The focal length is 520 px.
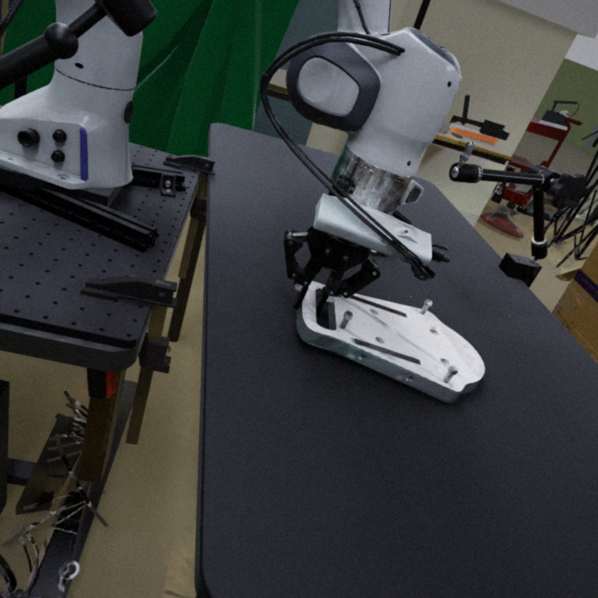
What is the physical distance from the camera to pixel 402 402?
0.659 meters

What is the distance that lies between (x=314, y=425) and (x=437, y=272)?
1.843 ft

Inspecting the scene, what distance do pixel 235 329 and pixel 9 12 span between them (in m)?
0.545

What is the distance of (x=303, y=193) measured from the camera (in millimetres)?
1179

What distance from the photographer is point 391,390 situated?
67.2 cm

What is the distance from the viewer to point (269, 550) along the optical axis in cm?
43.7

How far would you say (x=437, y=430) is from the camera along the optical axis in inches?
24.97

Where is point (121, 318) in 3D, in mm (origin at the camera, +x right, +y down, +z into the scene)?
(-208, 23, 613)

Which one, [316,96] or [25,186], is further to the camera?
[25,186]

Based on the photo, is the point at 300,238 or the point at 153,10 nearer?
the point at 153,10

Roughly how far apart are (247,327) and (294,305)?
0.070 m

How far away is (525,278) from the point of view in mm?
1147

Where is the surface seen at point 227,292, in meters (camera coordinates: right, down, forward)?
(-0.101, -0.009, 0.745)

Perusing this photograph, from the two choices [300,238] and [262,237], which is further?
[262,237]

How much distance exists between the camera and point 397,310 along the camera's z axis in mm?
793

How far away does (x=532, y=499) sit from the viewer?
58.5cm

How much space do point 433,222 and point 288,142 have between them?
2.707 feet
